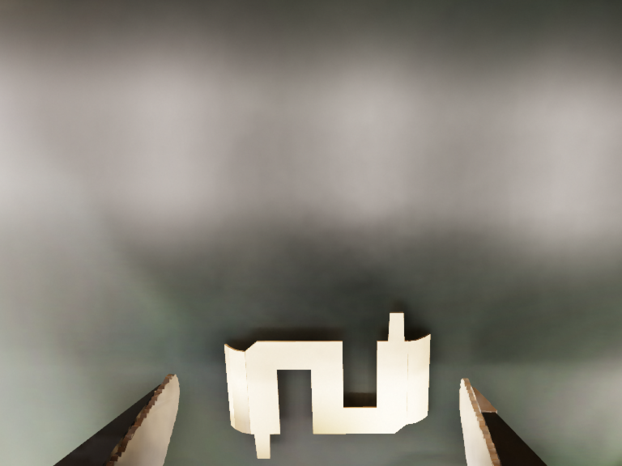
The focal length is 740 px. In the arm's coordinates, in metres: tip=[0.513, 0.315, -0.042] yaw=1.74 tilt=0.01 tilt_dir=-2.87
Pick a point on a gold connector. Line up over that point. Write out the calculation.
Gold connector: at (253, 375)
Going straight down, the gripper lands at: (320, 369)
Offset right in the picture ≈ -0.009 m
Offset up in the picture ≈ 0.000 m
Picture right, in the arm's axes = (cos(yaw), sin(yaw)) = (cos(1.74), sin(1.74)) = (-0.168, 0.986)
Picture up, in the arm's axes = (-sin(yaw), cos(yaw)) = (-0.986, -0.168)
Move = offset right · picture right + offset up · picture up = -0.009 · (-0.168, 0.986) + 0.000 · (-0.986, -0.168) = (0.002, -0.009) m
Goal = tip + move = (0.513, 0.315) + (0.002, -0.009) = (0.515, 0.306) m
Length of the move = √(0.002² + (-0.009)²) = 0.009 m
Lined up already (within 0.02 m)? 0.009 < 0.02, so yes
